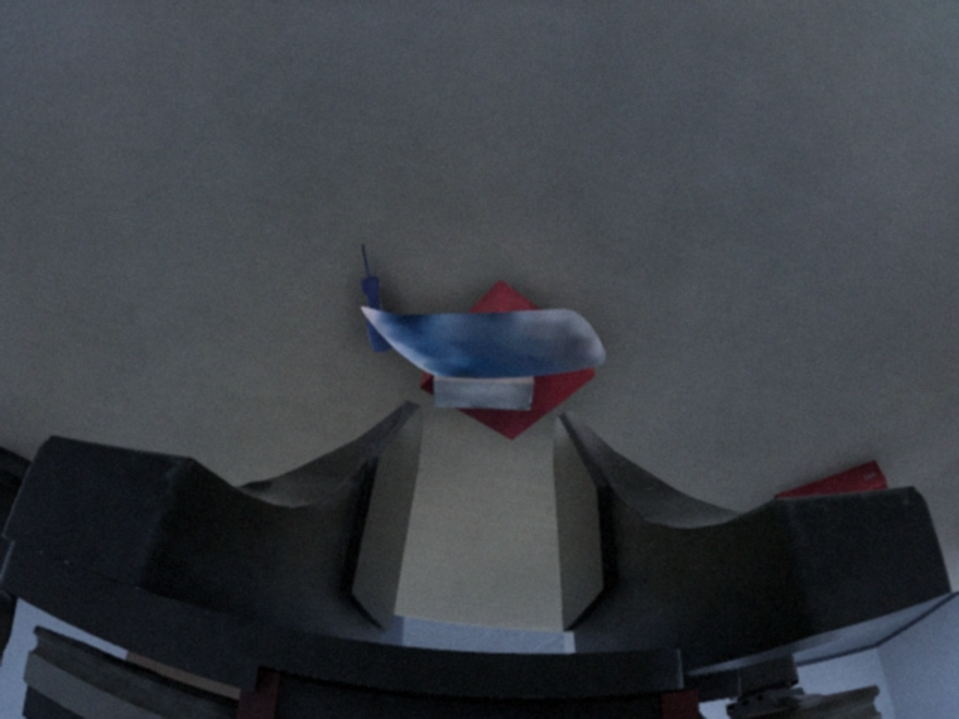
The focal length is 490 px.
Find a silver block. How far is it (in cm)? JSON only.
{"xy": [474, 394], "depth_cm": 14.8}
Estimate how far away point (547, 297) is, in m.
0.15
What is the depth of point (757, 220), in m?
0.13
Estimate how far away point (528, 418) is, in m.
0.16
